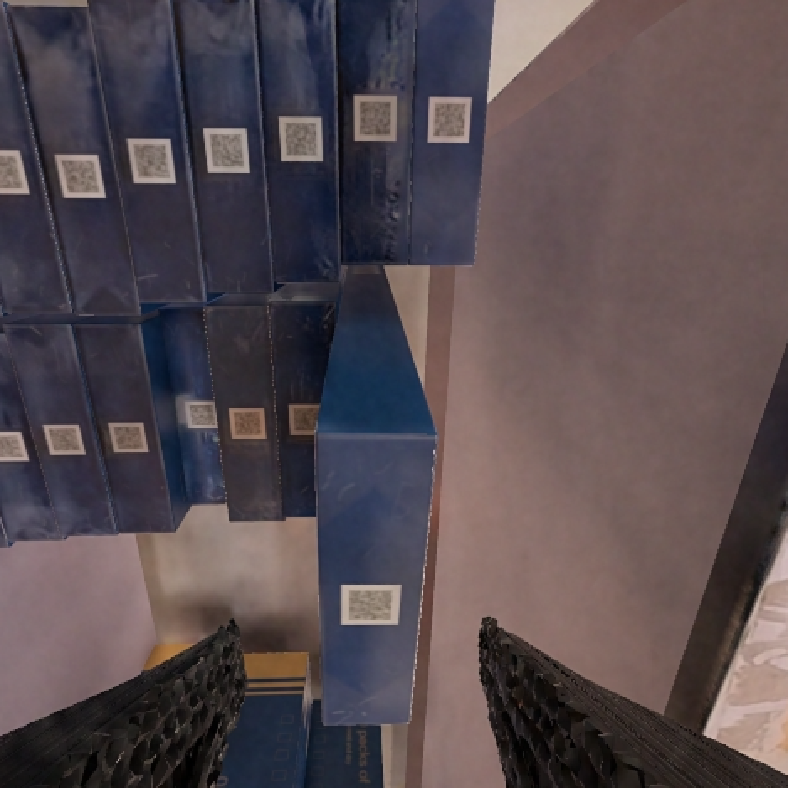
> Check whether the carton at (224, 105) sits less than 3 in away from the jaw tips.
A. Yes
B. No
B. No
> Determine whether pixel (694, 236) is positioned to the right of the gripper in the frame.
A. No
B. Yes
B. Yes
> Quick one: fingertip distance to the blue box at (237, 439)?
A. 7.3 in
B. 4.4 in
B. 4.4 in
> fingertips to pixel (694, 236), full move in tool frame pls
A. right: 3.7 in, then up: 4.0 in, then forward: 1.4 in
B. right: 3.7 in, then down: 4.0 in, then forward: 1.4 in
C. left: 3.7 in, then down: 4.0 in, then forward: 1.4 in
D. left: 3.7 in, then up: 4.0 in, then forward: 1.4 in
A. right: 3.7 in, then up: 4.0 in, then forward: 1.4 in
